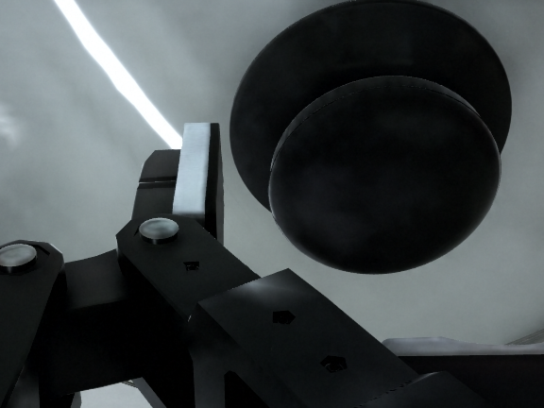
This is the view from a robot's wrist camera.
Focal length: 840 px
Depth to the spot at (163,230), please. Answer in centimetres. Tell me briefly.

11.2 centimetres from the camera.

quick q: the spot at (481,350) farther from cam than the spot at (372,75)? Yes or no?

No.

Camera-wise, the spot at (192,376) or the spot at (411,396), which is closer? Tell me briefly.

I'd say the spot at (411,396).

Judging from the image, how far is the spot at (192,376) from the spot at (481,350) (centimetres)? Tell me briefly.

Around 4.2 centimetres.

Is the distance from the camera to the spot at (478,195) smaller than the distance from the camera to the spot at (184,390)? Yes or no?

No.

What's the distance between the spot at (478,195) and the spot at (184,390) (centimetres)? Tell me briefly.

About 7.4 centimetres, straight-line.

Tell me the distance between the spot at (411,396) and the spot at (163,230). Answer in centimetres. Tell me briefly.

Around 4.7 centimetres, point to point.

